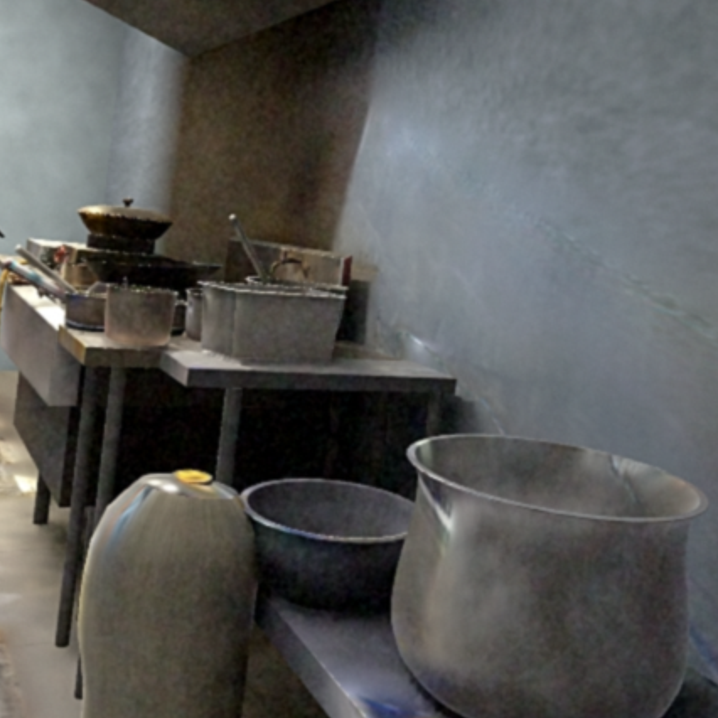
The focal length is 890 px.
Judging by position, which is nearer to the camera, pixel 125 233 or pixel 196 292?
pixel 196 292

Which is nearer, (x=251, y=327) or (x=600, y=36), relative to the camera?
(x=600, y=36)

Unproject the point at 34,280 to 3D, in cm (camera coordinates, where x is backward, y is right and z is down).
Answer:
(-218.1, -79.8, -19.6)

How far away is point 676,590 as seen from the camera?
48.48 inches

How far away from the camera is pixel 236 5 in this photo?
10.524 ft

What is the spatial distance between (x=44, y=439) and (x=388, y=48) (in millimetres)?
1470

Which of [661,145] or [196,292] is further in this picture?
[196,292]

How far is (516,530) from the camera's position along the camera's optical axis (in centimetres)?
117.0

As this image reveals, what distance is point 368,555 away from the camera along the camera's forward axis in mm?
1468

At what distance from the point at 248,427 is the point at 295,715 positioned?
0.734 metres

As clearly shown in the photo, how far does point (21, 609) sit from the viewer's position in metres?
2.427

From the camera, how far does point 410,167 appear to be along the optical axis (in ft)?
7.780

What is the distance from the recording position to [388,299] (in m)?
2.452

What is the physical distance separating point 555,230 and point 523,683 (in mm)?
987

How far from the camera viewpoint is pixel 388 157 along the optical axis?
2.476 metres

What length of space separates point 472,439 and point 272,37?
227.3 cm

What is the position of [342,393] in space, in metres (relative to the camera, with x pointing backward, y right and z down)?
(-2.504, -0.045, 0.090)

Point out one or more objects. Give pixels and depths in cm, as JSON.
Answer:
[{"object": "dark gray basin", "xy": [322, 565], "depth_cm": 146.1}, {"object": "rectangular metal container", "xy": [250, 317], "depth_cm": 192.5}, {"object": "steel container", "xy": [142, 319], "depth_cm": 194.8}, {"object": "stock pot", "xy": [528, 602], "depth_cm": 116.8}]
